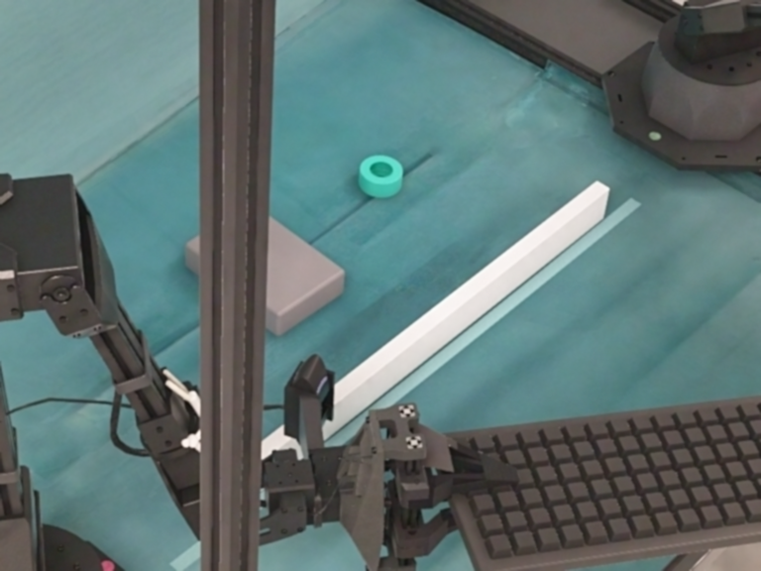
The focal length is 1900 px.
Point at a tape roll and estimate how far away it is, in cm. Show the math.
Pixel: (377, 167)
Endpoints: (359, 176), (402, 176)
Span in the image = 402 - 359 = 43 px
Physical span ~ 4.2 cm
Distance = focal length * physical span / span in the image = 1900 * 4.2 / 43 = 185.6 cm
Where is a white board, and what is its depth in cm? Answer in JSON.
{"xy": [538, 253], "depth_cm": 182.4}
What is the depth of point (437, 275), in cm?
183.3
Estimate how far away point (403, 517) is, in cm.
141.2
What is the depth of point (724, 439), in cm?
148.8
